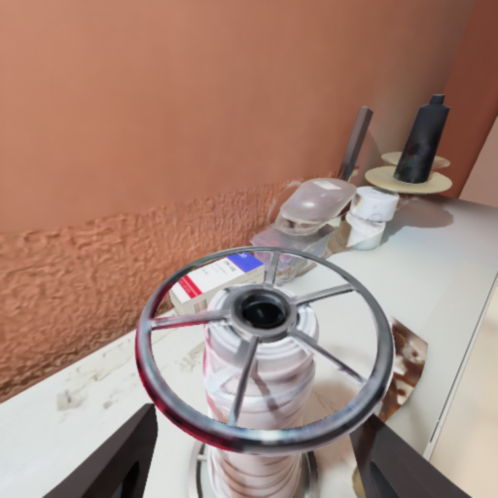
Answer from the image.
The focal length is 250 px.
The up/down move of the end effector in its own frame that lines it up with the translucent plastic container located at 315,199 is 53 millimeters up.
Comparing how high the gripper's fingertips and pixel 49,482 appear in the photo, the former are higher.
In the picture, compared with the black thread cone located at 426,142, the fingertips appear lower.
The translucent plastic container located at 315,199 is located 243 millimeters from the end effector's fingertips.
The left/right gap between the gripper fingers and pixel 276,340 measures 8 millimeters to the right.
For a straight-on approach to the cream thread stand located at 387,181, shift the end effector 216 millimeters to the right and 71 millimeters up.
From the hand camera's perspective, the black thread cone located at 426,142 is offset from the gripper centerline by 123 millimeters up.
